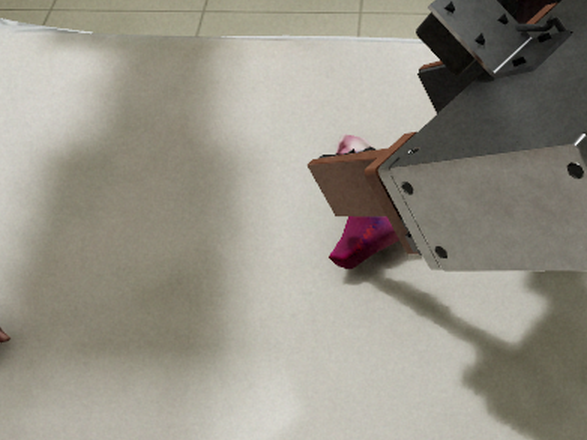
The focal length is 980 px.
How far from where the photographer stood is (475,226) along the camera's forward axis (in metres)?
0.316

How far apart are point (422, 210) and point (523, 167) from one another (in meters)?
0.051

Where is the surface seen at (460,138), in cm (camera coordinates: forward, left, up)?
(31.7, -5.4, 2.6)

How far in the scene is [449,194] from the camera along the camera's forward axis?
1.034 feet

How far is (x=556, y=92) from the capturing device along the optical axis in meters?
0.310

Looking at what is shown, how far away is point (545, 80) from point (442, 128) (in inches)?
1.49

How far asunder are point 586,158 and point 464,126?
0.202 feet

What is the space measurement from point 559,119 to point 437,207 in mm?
53

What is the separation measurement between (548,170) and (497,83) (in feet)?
0.249

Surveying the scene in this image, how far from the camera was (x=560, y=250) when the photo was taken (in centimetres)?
29.6

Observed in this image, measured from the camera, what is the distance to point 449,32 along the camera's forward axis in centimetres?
35.7

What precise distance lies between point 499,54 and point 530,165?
0.085m

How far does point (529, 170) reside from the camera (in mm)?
285

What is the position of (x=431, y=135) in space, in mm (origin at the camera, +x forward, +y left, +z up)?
(334, -47, 29)

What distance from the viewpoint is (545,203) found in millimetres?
289

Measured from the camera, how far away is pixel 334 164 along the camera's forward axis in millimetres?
395

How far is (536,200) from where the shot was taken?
29.1 centimetres

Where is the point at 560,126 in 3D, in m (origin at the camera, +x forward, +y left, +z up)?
(0.283, -0.078, 0.027)
